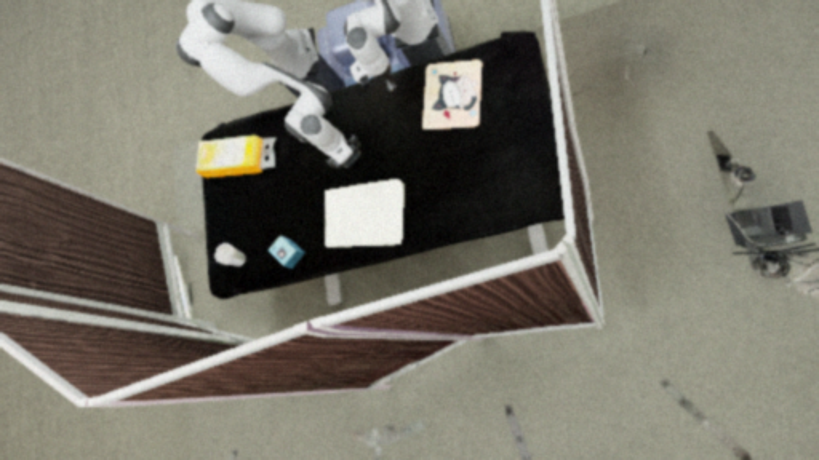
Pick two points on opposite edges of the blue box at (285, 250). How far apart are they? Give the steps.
Real size: about 11.3 cm
Edge pixels: (275, 240), (297, 262)
Apparent size = sqrt((297 - 275)^2 + (262 - 240)^2) = 31 px
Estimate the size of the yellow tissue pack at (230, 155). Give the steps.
Real size: about 31.5 cm
Edge pixels: (196, 159), (273, 152)
Apparent size = sqrt((273 - 196)^2 + (159 - 152)^2) = 77 px
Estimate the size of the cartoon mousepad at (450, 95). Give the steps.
Real size: about 20.1 cm
Edge pixels: (425, 95), (479, 95)
Apparent size = 479 - 425 = 54 px
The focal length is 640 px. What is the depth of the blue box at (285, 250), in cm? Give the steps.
Depth = focal length * real size / apparent size = 640 * 11.3 / 31 = 233.3 cm
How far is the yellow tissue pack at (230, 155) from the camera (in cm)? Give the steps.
Depth = focal length * real size / apparent size = 640 * 31.5 / 77 = 261.8 cm
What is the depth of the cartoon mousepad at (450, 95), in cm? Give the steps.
Depth = focal length * real size / apparent size = 640 * 20.1 / 54 = 238.2 cm
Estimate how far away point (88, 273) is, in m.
2.526
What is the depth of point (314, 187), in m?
2.414
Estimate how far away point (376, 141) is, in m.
2.381
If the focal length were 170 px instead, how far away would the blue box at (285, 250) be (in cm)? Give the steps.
Depth = focal length * real size / apparent size = 170 * 11.3 / 31 = 62.0 cm
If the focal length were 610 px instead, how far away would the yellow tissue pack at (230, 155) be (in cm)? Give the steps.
Depth = focal length * real size / apparent size = 610 * 31.5 / 77 = 249.5 cm
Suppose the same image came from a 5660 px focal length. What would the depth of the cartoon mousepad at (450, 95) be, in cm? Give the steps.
Depth = focal length * real size / apparent size = 5660 * 20.1 / 54 = 2106.8 cm
